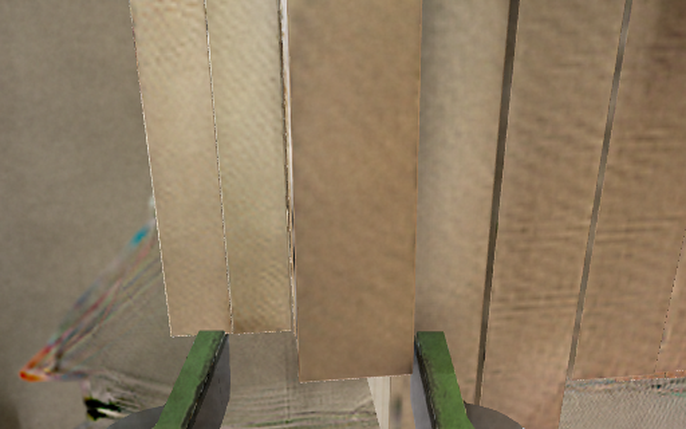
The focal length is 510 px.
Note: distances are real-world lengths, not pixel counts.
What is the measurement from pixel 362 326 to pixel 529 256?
6.0 cm

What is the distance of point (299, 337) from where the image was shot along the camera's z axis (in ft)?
0.401

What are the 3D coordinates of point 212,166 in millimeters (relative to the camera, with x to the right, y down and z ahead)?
(-57, -21, 221)

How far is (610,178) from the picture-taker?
144mm

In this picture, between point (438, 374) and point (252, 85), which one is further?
point (252, 85)

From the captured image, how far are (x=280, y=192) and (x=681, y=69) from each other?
153mm

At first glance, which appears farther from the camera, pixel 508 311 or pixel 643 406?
pixel 643 406

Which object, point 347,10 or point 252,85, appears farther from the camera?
point 252,85

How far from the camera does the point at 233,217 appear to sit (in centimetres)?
23.0

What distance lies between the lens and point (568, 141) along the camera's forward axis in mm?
142

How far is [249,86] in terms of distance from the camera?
213mm

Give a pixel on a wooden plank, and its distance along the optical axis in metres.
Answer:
(353, 105), 0.111 metres

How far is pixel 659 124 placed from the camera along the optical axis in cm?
14.1

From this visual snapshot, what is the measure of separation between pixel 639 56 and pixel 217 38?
15.1cm

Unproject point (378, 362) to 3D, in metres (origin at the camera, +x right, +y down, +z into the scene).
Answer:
(0.009, 0.037, 0.126)

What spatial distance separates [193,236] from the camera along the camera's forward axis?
0.230 meters

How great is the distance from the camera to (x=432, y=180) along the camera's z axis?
5.62 inches

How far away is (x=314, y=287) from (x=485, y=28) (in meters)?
0.080
